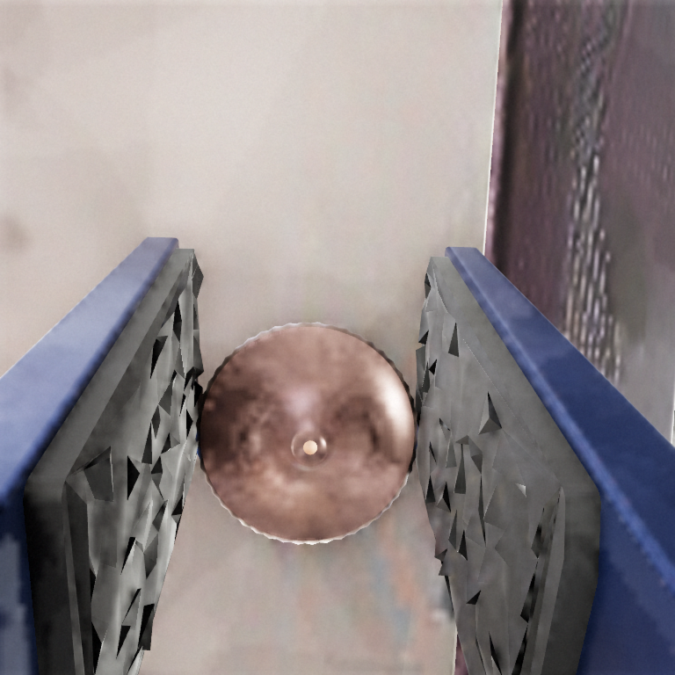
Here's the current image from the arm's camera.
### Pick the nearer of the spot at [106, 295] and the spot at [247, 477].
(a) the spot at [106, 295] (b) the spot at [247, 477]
(a) the spot at [106, 295]

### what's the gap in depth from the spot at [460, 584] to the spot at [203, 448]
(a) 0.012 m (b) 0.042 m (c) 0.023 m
(c) 0.023 m

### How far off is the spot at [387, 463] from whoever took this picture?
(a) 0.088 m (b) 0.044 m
(a) 0.088 m

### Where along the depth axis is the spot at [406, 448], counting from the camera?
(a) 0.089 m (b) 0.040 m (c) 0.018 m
(a) 0.089 m

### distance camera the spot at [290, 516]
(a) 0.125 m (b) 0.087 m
(b) 0.087 m

